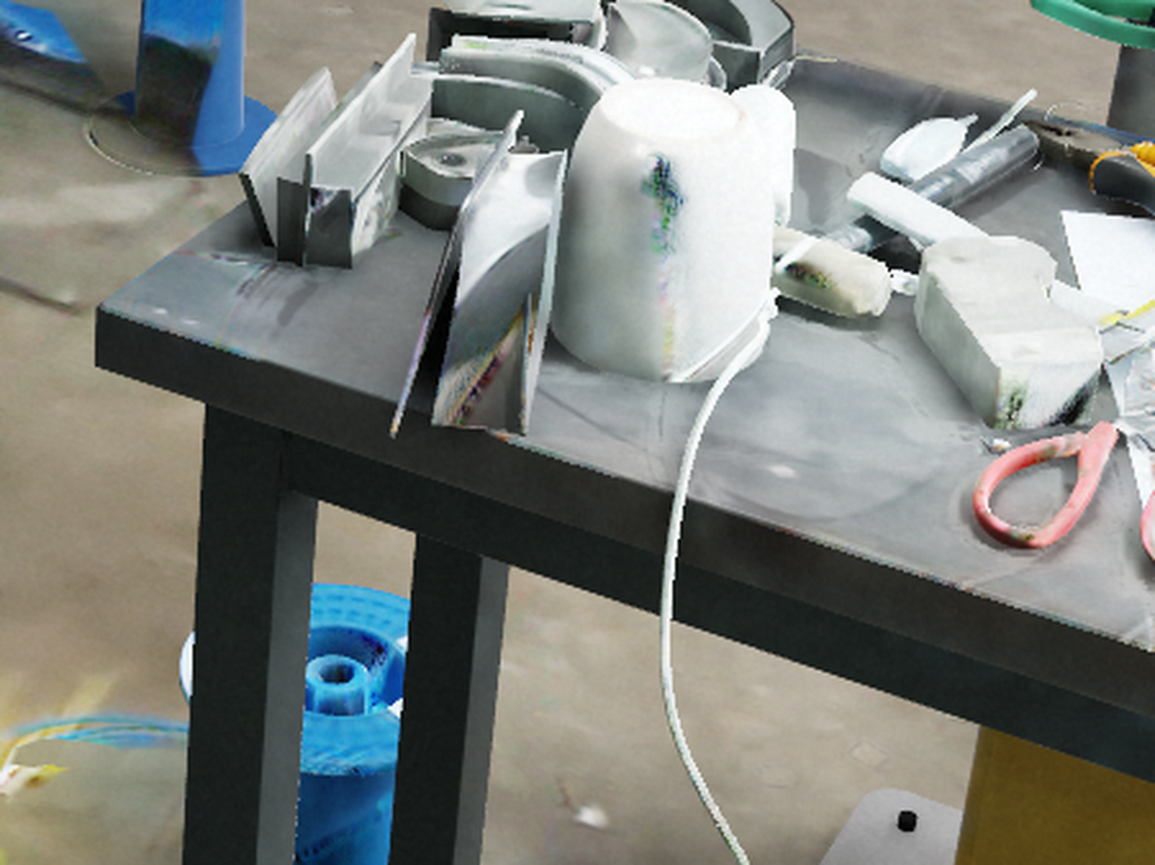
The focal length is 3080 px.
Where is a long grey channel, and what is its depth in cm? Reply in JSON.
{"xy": [329, 186], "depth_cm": 140.9}
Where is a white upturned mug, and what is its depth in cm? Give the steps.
Pixel: (663, 216)
Endpoints: (651, 381), (681, 79)
Apparent size = √((681 - 651)² + (381 - 79)²) = 303 px
True size ≈ 13.6 cm
Distance = focal length × true size / apparent size = 3080 × 13.6 / 303 = 138.2 cm
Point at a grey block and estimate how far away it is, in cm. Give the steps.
Pixel: (986, 311)
Endpoints: (949, 372), (1053, 305)
Apparent size = √((1053 - 949)² + (372 - 305)²) = 124 px
True size ≈ 5.5 cm
Distance = focal length × true size / apparent size = 3080 × 5.5 / 124 = 136.6 cm
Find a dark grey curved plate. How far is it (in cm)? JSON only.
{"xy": [499, 378], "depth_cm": 130.8}
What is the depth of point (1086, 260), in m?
1.51
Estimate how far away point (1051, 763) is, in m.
2.14
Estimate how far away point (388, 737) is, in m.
2.18
